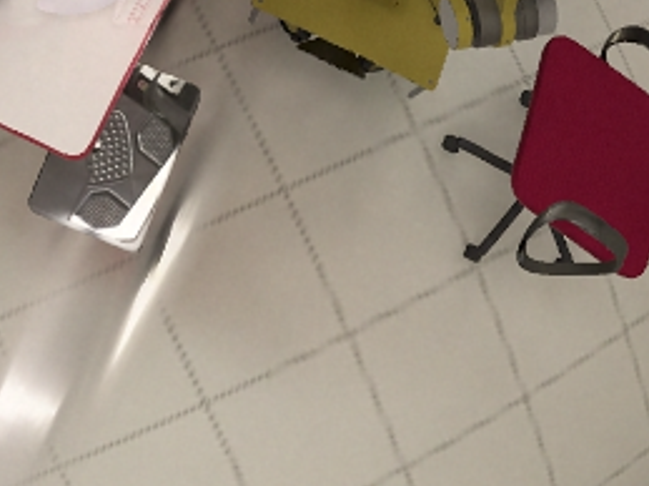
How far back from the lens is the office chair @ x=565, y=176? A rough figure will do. About 158 centimetres.
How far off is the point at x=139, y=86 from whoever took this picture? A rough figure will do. About 138 centimetres.
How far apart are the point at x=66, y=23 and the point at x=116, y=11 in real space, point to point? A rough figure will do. About 9 centimetres.
